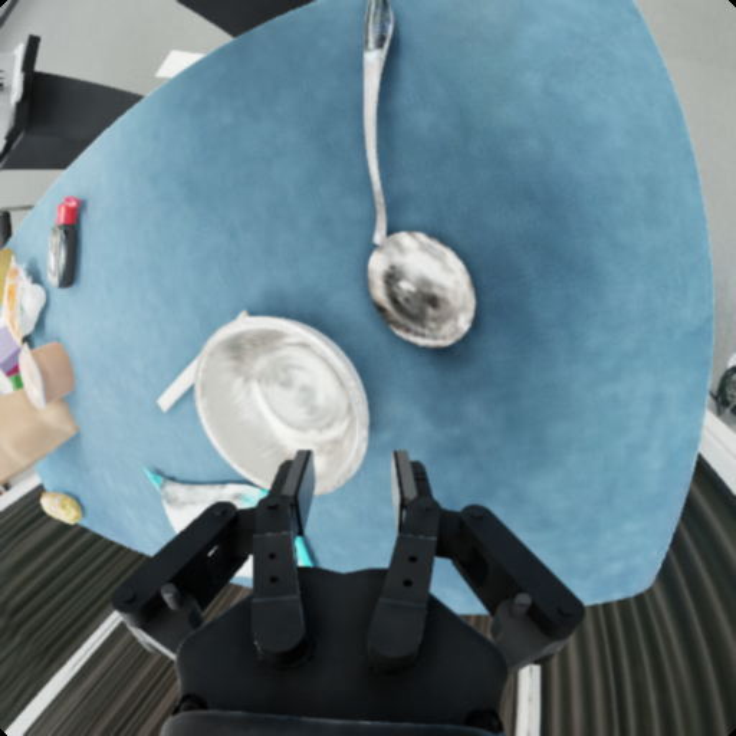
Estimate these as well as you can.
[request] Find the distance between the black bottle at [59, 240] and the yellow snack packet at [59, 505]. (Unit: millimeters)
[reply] 545 mm
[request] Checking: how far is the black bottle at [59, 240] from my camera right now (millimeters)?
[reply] 272 mm
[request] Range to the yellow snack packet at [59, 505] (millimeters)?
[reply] 485 mm
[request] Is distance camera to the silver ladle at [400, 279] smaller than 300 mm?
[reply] yes
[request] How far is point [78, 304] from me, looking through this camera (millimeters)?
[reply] 327 mm
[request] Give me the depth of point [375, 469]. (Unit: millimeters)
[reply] 280 mm
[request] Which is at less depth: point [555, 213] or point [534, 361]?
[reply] point [555, 213]
